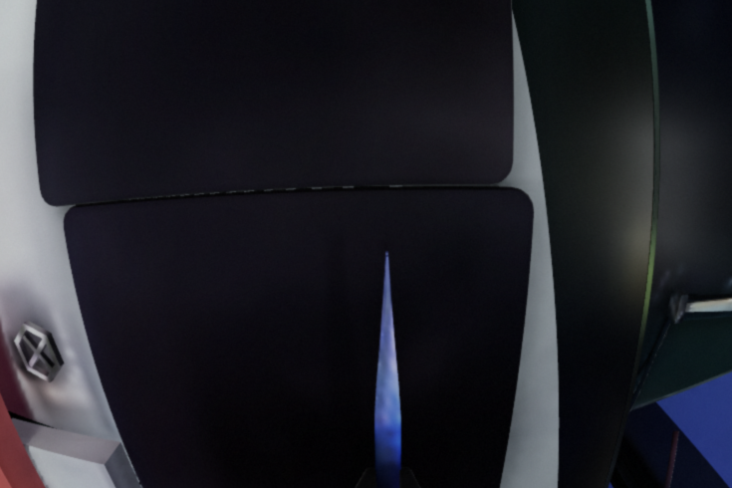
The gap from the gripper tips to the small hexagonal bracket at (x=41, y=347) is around 147 mm.
